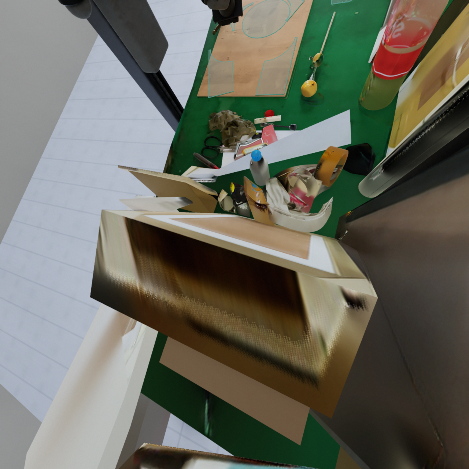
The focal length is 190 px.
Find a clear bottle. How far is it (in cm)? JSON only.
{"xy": [417, 15], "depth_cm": 34.7}
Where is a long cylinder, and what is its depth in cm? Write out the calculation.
Location: (400, 157)
Edge pixels: (412, 130), (434, 153)
Size in pixels = √((434 - 412)² + (153 - 130)²) = 32 px
Real size ≈ 5.7 cm
Depth = focal length · real size / size in pixels = 190 · 5.7 / 32 = 33.8 cm
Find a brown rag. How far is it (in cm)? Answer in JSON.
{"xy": [227, 120], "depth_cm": 64.3}
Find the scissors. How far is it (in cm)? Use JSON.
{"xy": [231, 149], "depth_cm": 64.0}
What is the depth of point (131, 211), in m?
0.269
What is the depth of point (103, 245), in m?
0.246
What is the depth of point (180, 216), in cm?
32.4
